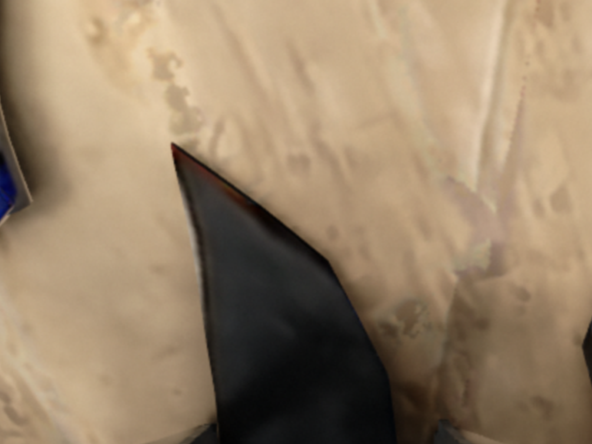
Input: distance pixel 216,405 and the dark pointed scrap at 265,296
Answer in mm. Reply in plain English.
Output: As the crow flies, pixel 216,405 to the dark pointed scrap at 265,296 is 36 mm.
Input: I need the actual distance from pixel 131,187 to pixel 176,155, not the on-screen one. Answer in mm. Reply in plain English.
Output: Taking depth into account, pixel 131,187 and pixel 176,155 are 15 mm apart.
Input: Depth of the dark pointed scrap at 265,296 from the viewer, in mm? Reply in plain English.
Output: The dark pointed scrap at 265,296 is at a depth of 187 mm.
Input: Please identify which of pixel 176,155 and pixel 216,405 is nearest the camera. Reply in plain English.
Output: Between pixel 216,405 and pixel 176,155, the nearer to the camera turns out to be pixel 176,155.
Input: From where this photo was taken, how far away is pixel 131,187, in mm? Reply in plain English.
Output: Pixel 131,187 sits 180 mm from the camera.
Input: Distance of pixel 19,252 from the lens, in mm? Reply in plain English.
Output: Looking through the camera, pixel 19,252 is about 188 mm away.
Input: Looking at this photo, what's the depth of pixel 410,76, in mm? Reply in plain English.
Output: From the lens, pixel 410,76 is about 167 mm away.
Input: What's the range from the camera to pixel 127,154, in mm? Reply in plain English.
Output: The distance between the camera and pixel 127,154 comes out to 177 mm.
